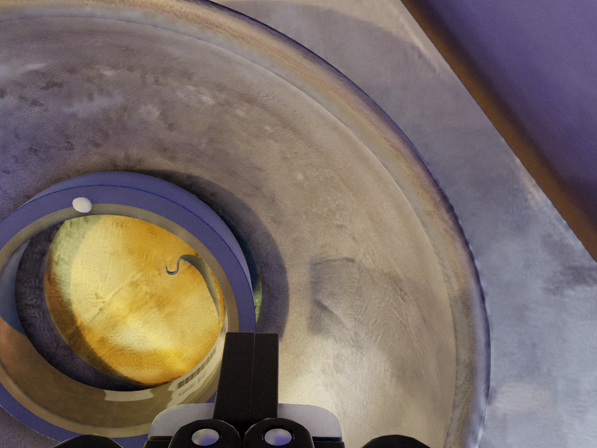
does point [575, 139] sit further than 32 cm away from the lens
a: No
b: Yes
a: No
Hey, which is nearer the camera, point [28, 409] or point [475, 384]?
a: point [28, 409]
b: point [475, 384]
b: point [475, 384]
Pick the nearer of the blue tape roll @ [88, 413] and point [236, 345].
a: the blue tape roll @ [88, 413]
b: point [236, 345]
b: point [236, 345]
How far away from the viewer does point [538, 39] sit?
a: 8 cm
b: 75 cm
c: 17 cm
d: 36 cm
c: 17 cm
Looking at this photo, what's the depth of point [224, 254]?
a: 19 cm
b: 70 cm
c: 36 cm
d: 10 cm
a: 19 cm
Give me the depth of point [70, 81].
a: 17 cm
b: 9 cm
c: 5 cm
a: 17 cm
